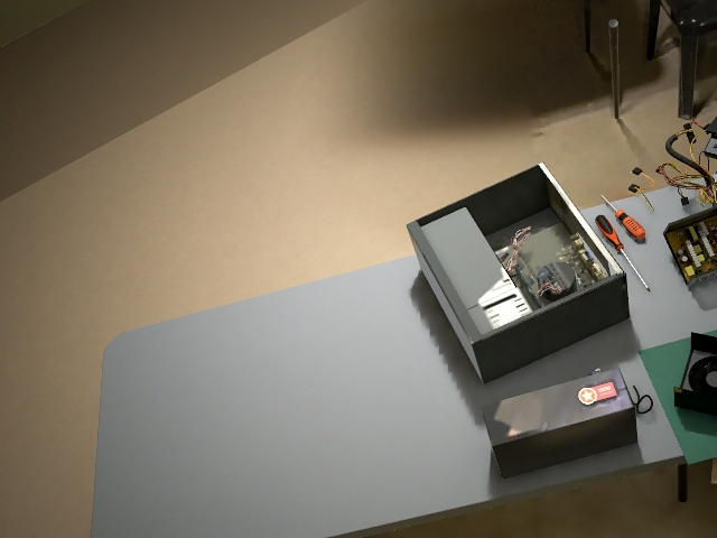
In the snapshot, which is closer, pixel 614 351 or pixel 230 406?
pixel 614 351

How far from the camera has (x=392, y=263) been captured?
252.7 cm

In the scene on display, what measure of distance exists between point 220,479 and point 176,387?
0.314 m

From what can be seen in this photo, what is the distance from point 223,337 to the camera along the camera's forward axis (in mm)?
2524

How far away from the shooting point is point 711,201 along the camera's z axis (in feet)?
7.345

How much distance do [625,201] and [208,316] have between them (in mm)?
1139

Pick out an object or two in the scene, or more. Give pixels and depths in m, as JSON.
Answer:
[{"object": "open grey computer case", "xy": [501, 254], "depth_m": 2.425}, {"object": "green mat", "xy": [683, 424], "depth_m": 2.040}, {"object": "orange screwdriver", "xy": [630, 222], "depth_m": 2.368}, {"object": "dark grey box", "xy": [548, 442], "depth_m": 1.977}]

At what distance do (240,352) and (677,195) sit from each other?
1186 mm

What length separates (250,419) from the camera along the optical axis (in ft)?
7.684

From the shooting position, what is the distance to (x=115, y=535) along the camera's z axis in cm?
224.2

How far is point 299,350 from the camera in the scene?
95.78 inches

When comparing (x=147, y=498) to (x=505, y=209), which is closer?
(x=147, y=498)

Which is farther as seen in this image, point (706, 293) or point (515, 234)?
point (515, 234)

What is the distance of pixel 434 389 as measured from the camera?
88.88 inches

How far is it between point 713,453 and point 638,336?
0.327 metres

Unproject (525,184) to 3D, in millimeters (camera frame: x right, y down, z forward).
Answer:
(421, -213, 2402)

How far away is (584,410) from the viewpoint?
195.0cm

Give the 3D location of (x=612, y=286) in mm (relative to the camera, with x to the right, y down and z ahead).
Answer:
(563, 39, 2121)
